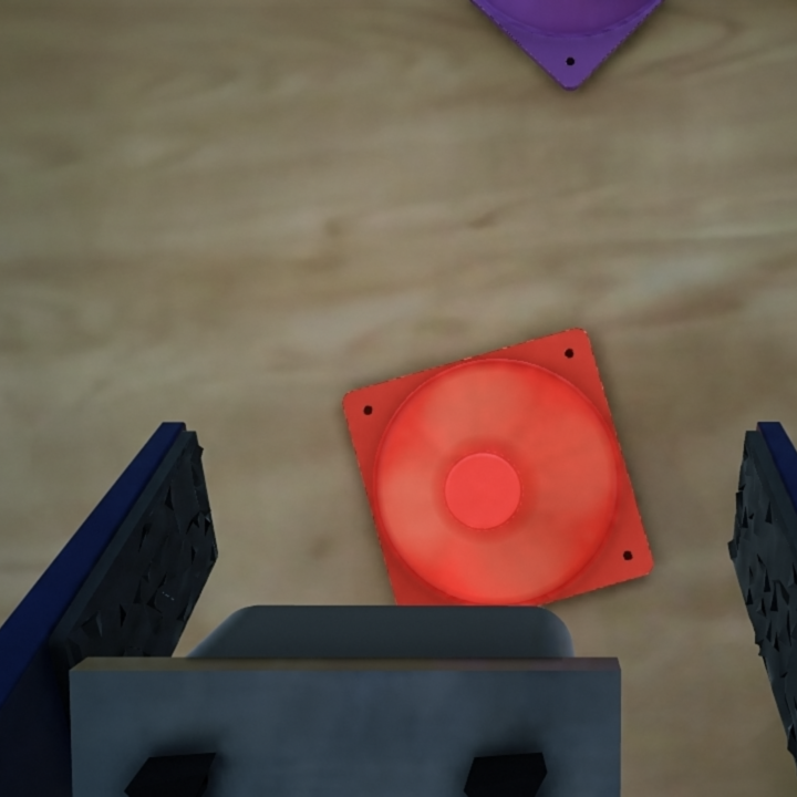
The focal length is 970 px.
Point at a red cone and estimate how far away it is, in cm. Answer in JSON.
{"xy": [492, 447], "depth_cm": 32.1}
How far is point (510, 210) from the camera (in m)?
0.498
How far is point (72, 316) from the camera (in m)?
0.494
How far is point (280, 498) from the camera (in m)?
0.488
